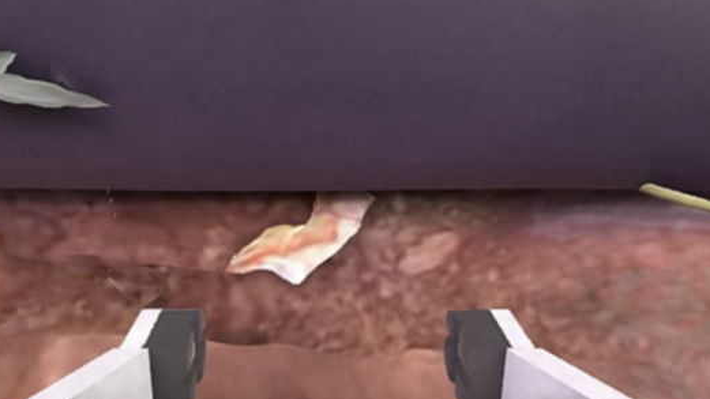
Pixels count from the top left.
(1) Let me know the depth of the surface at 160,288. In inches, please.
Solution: 7.9 inches
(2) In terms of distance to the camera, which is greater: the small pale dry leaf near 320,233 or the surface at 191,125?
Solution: the small pale dry leaf near 320,233
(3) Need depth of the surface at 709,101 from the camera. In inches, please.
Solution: 7.0 inches
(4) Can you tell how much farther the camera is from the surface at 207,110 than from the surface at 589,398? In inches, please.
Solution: 2.4 inches
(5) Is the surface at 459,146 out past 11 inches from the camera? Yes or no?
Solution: no
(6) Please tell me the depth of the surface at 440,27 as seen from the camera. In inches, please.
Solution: 6.3 inches
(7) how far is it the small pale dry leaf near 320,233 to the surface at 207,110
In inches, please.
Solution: 2.6 inches
